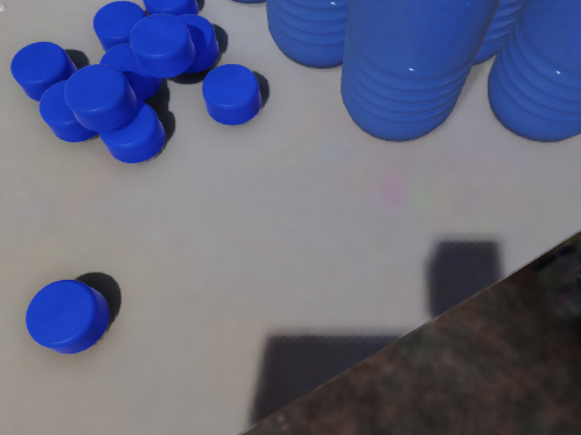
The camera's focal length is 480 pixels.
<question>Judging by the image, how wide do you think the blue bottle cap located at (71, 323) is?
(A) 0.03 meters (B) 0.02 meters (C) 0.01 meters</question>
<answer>(A) 0.03 meters</answer>
